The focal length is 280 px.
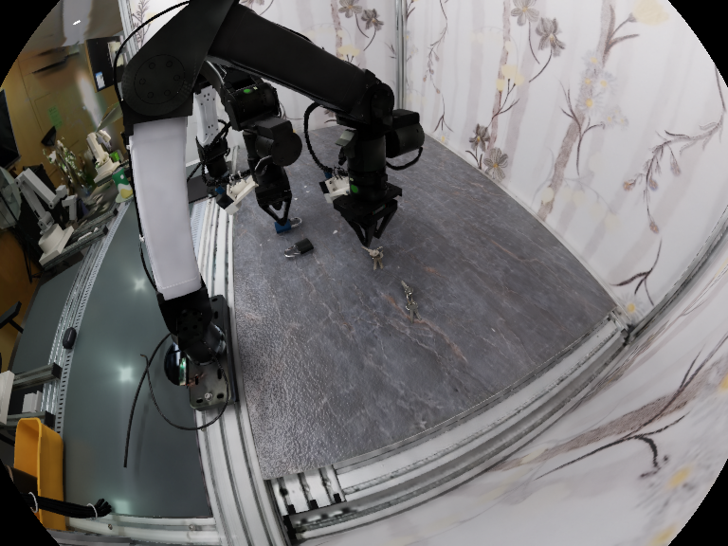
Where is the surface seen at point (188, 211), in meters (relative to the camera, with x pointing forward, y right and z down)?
(0.247, -0.181, -0.063)

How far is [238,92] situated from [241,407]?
48.6 cm

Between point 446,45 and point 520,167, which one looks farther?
point 446,45

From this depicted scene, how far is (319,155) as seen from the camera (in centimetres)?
85.5

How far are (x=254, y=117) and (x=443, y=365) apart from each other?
1.644ft

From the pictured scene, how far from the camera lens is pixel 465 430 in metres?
0.33

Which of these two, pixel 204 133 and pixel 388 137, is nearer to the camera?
pixel 388 137

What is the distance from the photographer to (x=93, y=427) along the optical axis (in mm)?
281

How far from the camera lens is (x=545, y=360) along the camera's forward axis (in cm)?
36.9

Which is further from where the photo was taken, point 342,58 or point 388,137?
point 342,58

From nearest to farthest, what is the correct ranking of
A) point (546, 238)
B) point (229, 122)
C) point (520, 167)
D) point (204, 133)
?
point (229, 122) → point (546, 238) → point (204, 133) → point (520, 167)

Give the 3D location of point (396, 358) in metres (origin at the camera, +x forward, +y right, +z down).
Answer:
(0.397, 0.048, 0.125)

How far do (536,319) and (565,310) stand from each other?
7.6 cm

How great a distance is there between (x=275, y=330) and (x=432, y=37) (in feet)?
3.47

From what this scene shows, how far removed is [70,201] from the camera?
0.56 metres

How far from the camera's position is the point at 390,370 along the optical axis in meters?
0.39

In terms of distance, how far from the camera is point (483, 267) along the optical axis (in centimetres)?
50.5

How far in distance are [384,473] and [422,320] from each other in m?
0.24

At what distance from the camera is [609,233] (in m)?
0.45

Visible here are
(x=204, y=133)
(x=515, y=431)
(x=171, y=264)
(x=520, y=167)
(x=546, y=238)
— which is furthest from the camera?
(x=520, y=167)

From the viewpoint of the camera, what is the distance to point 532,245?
0.54 metres

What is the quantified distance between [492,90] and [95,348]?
1.19 m

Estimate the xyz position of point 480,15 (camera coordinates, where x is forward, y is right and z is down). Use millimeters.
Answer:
(516, 332, -737)
